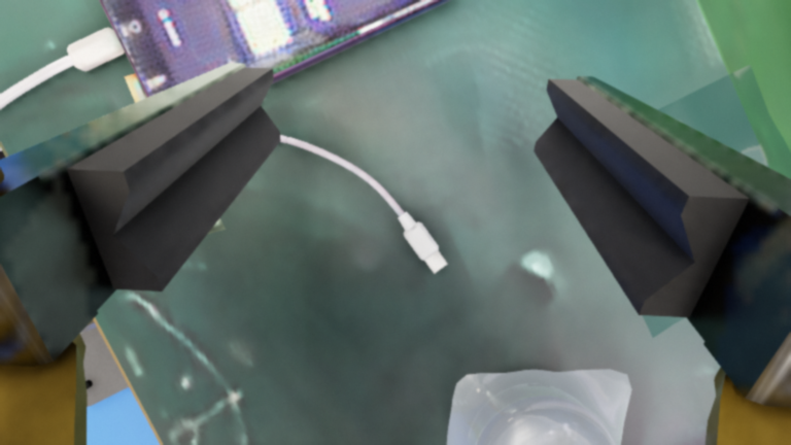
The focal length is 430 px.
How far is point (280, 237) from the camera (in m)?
0.181
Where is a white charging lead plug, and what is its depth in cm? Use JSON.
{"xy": [419, 243], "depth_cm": 17.6}
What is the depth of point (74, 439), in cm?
4.7
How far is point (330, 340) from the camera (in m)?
0.183
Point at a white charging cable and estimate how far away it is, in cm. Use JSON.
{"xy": [350, 165], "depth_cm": 17.7}
